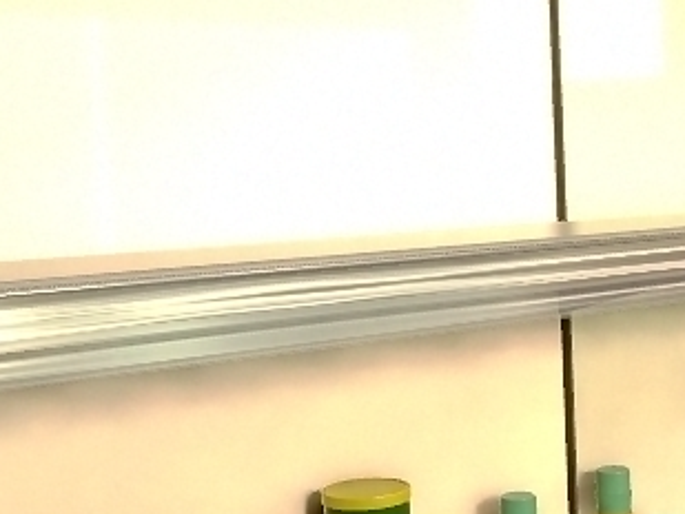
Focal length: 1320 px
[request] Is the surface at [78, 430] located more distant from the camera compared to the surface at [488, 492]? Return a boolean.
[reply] False
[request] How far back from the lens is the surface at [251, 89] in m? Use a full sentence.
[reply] As far as I can tell, the surface at [251, 89] is 1.035 m from the camera.
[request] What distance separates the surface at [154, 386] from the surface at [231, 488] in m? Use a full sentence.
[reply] The segment joining the surface at [154, 386] and the surface at [231, 488] has a length of 0.104 m.
